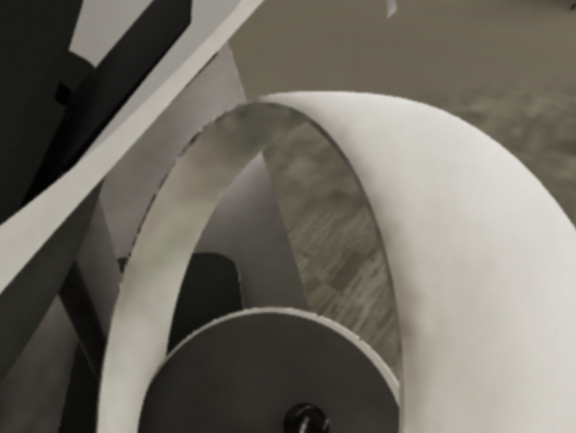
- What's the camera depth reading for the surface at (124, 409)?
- approximately 94 mm
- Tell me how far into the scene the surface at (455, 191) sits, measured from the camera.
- approximately 43 mm
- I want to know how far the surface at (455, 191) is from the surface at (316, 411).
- approximately 69 mm
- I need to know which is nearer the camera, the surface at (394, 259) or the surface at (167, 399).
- the surface at (394, 259)
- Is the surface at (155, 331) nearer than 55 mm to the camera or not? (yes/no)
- no
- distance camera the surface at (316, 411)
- approximately 94 mm
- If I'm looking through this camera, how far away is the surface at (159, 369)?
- approximately 106 mm
